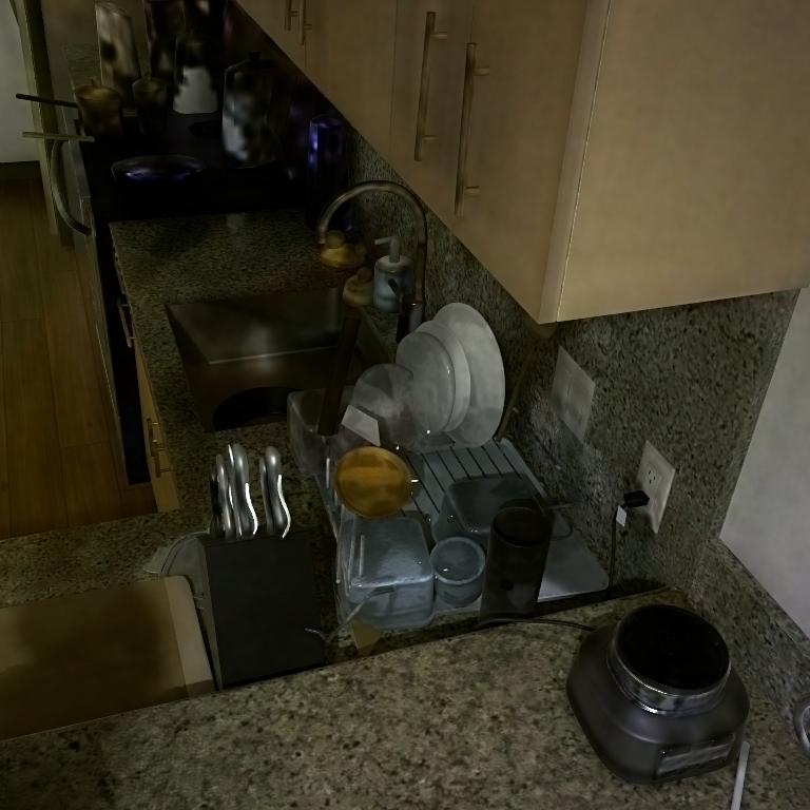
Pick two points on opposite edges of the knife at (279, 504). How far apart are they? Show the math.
Actual size ≈ 11.5 cm
Endpoints: (272, 446), (284, 538)
Apparent size = √((284 - 272)² + (538 - 446)²) = 93 px
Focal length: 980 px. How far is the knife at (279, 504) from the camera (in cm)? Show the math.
Depth = focal length × actual size / apparent size = 980 × 11.5 / 93 = 121.2 cm
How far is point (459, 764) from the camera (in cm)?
107.5
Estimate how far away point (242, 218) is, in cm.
248.3
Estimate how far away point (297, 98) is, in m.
2.45
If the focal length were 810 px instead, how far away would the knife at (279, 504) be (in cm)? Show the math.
Depth = focal length × actual size / apparent size = 810 × 11.5 / 93 = 100.2 cm
